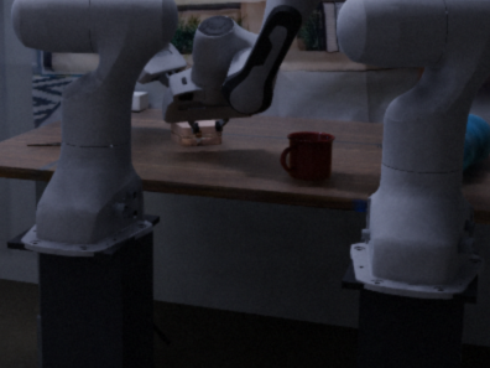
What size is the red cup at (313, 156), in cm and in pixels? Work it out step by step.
Real size ≈ 9.9 cm
Endpoints: (282, 153), (331, 158)
Apparent size = √((331 - 282)² + (158 - 153)²) = 49 px
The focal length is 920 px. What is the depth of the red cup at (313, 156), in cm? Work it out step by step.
Depth = focal length × real size / apparent size = 920 × 9.9 / 49 = 185.9 cm
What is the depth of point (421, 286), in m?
1.186
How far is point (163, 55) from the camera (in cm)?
210.5
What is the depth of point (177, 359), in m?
2.968
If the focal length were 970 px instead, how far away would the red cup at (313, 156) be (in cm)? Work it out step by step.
Depth = focal length × real size / apparent size = 970 × 9.9 / 49 = 196.0 cm
